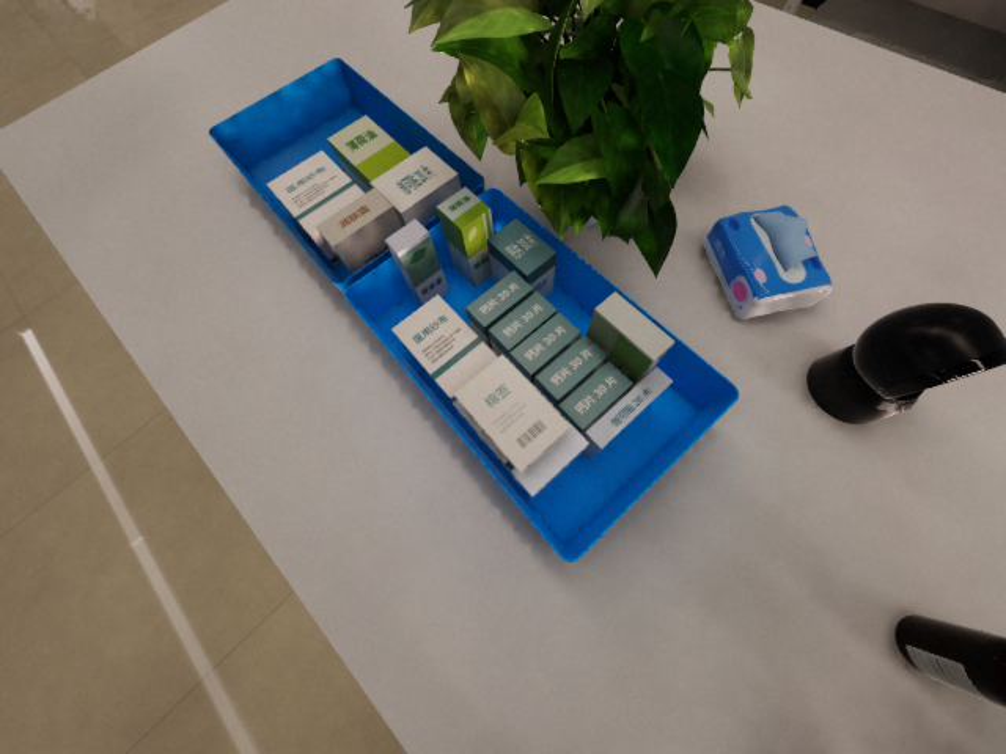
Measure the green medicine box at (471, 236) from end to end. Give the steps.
Physical size: about 11.8 cm
Opposite edges: (458, 191), (485, 281)
Size in the image = sqrt((485 - 458)^2 + (281 - 191)^2) = 94 px
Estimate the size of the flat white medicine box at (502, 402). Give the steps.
Physical size: about 9.6 cm
Opposite edges: (477, 374), (546, 450)
Size in the image = sqrt((546 - 477)^2 + (450 - 374)^2) = 103 px
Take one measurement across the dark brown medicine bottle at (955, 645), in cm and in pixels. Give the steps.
Physical size: about 4.8 cm
Opposite edges: (946, 683), (961, 625)
Size in the image = sqrt((961 - 946)^2 + (683 - 625)^2) = 60 px
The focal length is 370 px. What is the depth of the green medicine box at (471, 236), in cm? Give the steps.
Distance from the camera = focal length * physical size / size in the image = 370 * 11.8 / 94 = 46.4 cm
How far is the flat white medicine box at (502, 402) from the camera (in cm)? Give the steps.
Distance from the camera = focal length * physical size / size in the image = 370 * 9.6 / 103 = 34.5 cm
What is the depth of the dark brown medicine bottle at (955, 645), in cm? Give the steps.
Distance from the camera = focal length * physical size / size in the image = 370 * 4.8 / 60 = 29.6 cm
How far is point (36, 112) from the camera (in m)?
0.707
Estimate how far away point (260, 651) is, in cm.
100.2
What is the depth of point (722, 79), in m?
0.611
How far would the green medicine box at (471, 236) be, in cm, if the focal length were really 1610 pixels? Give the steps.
Distance from the camera = focal length * physical size / size in the image = 1610 * 11.8 / 94 = 202.1 cm
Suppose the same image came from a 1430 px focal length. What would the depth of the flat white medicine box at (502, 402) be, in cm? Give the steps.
Distance from the camera = focal length * physical size / size in the image = 1430 * 9.6 / 103 = 133.3 cm
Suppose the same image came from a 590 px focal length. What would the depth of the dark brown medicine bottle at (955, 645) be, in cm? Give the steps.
Distance from the camera = focal length * physical size / size in the image = 590 * 4.8 / 60 = 47.2 cm
